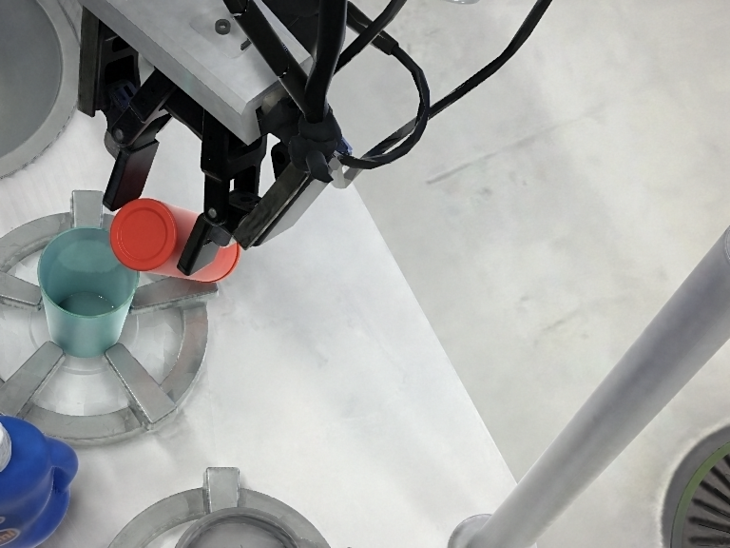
Estimate the distance from the camera to the point at <79, 122>. In cm, please.
89.2
Which of the two, the point at <122, 87> or the point at <182, 78>, is further from the camera?
point at <122, 87>
Give me the range from the camera to the point at <191, 284>. In cm, please.
83.4
